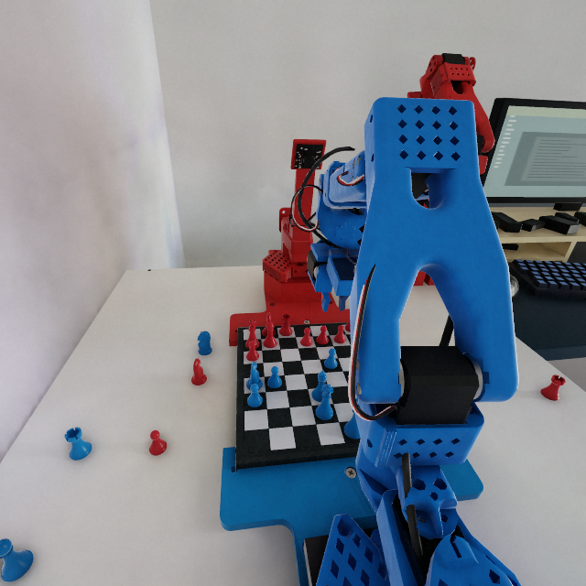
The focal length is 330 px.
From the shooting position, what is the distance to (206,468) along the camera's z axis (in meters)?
0.280

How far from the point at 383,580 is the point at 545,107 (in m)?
0.886

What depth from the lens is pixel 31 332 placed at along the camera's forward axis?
331 millimetres

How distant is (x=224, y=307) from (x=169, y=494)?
27.5 cm

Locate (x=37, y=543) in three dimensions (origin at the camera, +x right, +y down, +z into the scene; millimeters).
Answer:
(-177, 174, 229)

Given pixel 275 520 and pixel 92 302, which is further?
pixel 92 302

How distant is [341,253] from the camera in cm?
33.3

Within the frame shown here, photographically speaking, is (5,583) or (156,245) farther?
(156,245)

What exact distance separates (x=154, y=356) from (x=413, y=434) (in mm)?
335

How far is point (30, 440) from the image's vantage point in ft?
0.971

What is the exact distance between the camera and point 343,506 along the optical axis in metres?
0.249

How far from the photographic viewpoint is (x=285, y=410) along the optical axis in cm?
31.5

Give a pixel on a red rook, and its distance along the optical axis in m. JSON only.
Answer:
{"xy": [551, 390], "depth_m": 0.362}

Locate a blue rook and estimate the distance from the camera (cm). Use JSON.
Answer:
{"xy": [74, 454], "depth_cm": 28.1}

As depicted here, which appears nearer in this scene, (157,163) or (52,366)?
(52,366)

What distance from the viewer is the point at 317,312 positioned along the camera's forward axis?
1.571 feet

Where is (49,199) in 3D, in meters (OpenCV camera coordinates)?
(-0.273, -0.105, 0.371)

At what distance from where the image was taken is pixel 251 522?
0.238m

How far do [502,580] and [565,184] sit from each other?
94.5 centimetres
